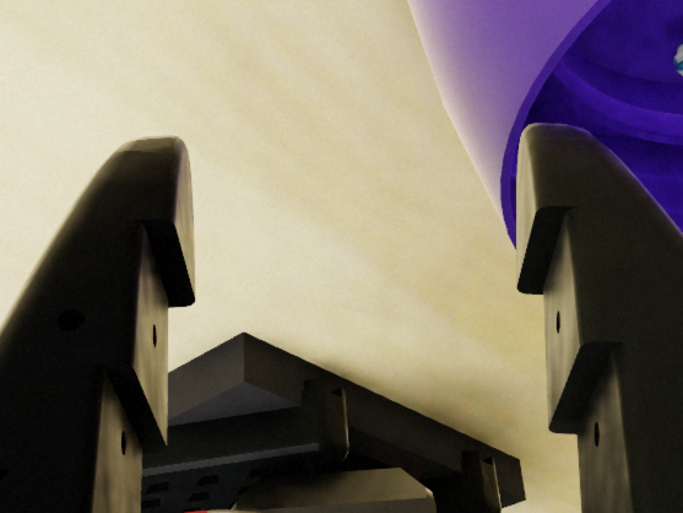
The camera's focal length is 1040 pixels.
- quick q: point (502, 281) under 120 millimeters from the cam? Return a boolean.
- False
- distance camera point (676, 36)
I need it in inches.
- About 5.7 inches
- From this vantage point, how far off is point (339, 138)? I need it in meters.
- About 0.162 meters
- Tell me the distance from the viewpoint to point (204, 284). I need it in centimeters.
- About 19.4 centimeters
